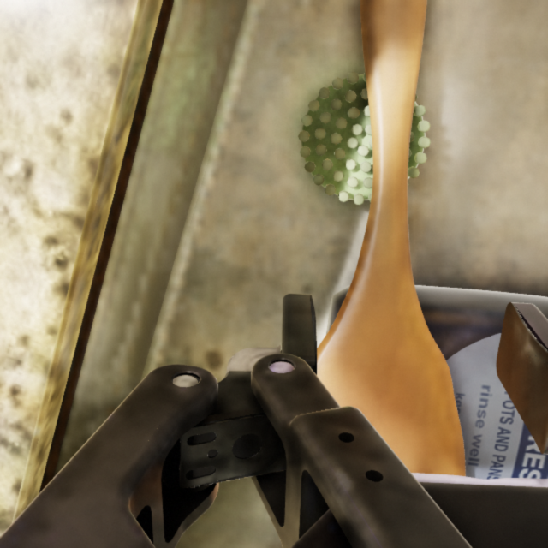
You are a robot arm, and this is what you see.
estimated depth of the surface at column 119, row 489 (cm): 8.9
distance camera to the surface at column 133, row 152 (cm): 29.6
the surface at column 190, row 271 depth estimate (cm): 33.9
the surface at column 236, row 343 camera depth (cm): 34.8
camera-to-surface at column 329, row 367 distance (cm): 28.2
dist the surface at column 329, row 367 to the surface at column 119, row 489 (cm): 19.9
camera depth of the surface at column 211, row 368 (cm): 35.3
